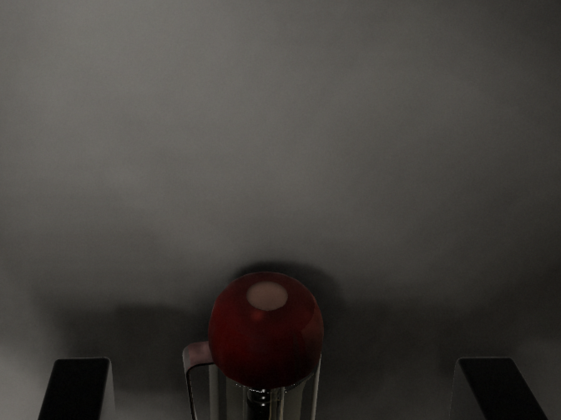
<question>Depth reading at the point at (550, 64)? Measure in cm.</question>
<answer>About 10.3 centimetres.</answer>
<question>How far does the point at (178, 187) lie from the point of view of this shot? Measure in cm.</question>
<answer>It's about 11.1 centimetres away.</answer>
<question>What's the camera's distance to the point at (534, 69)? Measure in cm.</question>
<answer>10.3 centimetres, roughly.</answer>
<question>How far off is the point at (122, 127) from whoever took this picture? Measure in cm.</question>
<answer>Estimated at 10.5 centimetres.</answer>
